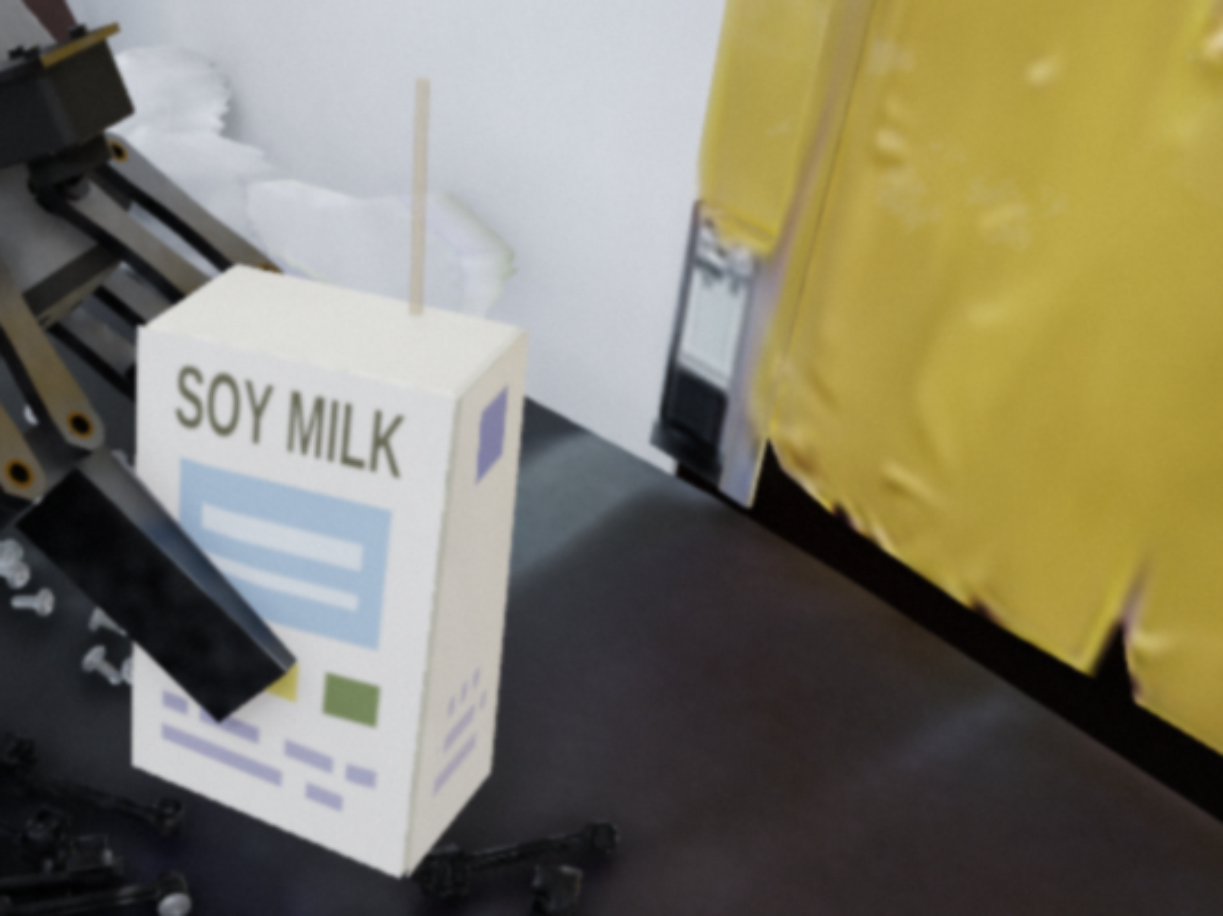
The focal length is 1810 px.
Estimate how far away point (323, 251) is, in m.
0.63
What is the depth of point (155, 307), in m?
0.42
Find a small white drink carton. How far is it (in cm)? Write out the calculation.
Pixel: (285, 451)
Edge pixels: (136, 453), (515, 486)
Apparent size = sqrt((515 - 136)**2 + (486 - 453)**2) = 380 px
True size ~ 7.5 cm
Depth = focal length * true size / apparent size = 1810 * 7.5 / 380 = 35.7 cm
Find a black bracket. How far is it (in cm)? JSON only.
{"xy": [39, 851], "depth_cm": 40.3}
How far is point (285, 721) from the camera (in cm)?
36.3
